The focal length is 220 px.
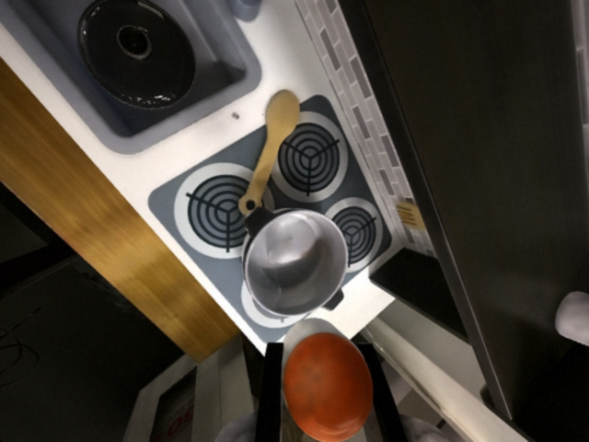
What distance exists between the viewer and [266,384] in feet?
0.246

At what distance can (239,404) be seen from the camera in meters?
0.730

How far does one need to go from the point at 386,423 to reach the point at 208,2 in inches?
13.99

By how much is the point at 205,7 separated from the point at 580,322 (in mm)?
429

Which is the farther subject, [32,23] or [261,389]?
[32,23]

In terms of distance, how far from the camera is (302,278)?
0.319 meters

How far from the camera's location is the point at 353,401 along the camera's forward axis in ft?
0.207

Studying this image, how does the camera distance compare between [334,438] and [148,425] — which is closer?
[334,438]

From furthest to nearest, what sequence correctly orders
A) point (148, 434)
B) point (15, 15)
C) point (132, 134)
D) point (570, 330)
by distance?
point (148, 434) > point (132, 134) > point (15, 15) > point (570, 330)

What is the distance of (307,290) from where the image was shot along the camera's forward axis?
300 millimetres

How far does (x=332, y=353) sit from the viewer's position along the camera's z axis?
0.070 meters

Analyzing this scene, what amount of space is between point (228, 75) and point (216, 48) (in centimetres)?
3.1

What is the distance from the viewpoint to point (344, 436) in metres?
0.064

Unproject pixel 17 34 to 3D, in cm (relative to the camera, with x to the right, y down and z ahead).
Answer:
(-23.4, -15.7, 18.8)

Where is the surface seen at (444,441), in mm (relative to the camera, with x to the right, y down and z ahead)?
(42, 62, 63)

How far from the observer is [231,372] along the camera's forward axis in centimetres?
86.3

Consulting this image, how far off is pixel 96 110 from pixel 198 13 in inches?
6.72
